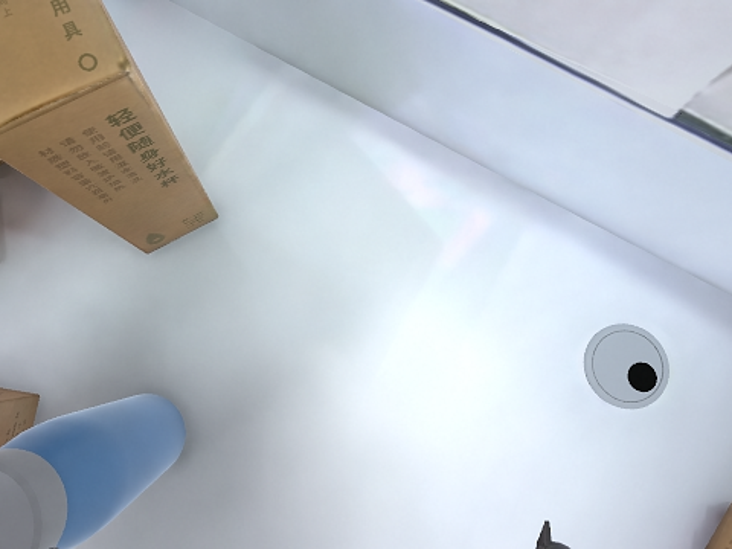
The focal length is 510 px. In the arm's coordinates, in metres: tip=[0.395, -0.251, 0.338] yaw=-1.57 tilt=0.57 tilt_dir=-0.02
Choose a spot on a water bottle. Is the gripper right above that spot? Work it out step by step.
Water bottle: pixel (95, 458)
Going straight down, the gripper lands at: (296, 405)
Gap right in the image ≈ -0.084 m
Gap up in the image ≈ -0.006 m
Image right, in the arm's axes = (cos(yaw), sin(yaw)) = (cos(-1.57), sin(-1.57)) = (0.001, -1.000)
Image up, in the arm's axes = (-sin(yaw), cos(yaw)) = (1.000, 0.001)
Move = gap right · image right + gap up · image up = -0.084 · (0.001, -1.000) + (-0.006) · (1.000, 0.001) = (-0.006, 0.084) m
Goal = tip + move = (0.395, -0.251) + (-0.006, 0.084) = (0.389, -0.167) m
Length of the move = √((-0.006)² + 0.084²) = 0.084 m
Lined up (within 0.02 m)? 0.084 ≥ 0.02, so no
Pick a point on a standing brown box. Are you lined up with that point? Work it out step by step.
Standing brown box: pixel (64, 61)
Going straight down, the gripper lands at: (296, 405)
Gap right in the image ≈ -0.083 m
Gap up in the image ≈ 0.138 m
Image right, in the arm's axes = (cos(yaw), sin(yaw)) = (cos(-1.57), sin(-1.57)) = (0.001, -1.000)
Image up, in the arm's axes = (-sin(yaw), cos(yaw)) = (1.000, 0.001)
Move = gap right · image right + gap up · image up = -0.083 · (0.001, -1.000) + 0.138 · (1.000, 0.001) = (0.138, 0.083) m
Goal = tip + move = (0.395, -0.251) + (0.138, 0.083) = (0.533, -0.168) m
Length of the move = √(0.138² + 0.083²) = 0.161 m
Lined up (within 0.02 m)? 0.161 ≥ 0.02, so no
